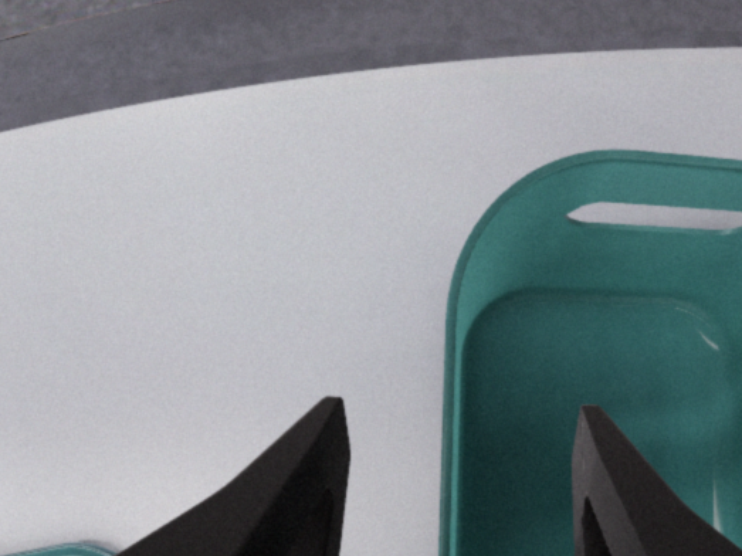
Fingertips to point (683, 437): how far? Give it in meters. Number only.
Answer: 0.255
